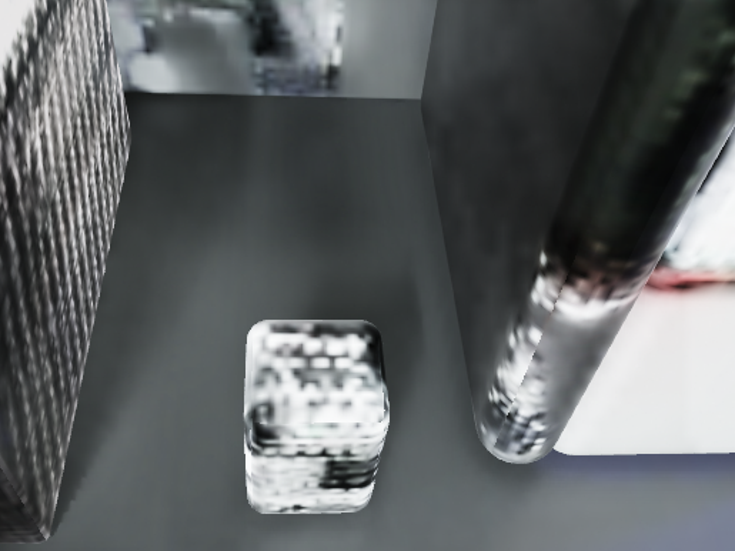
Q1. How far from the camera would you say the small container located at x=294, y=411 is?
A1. 7.3 in.

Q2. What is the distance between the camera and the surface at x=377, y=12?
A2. 12.8 in.

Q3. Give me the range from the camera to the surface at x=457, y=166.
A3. 10.4 in.

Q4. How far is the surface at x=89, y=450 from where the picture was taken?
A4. 9.2 in.

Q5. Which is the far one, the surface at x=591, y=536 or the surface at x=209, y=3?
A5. The surface at x=209, y=3.

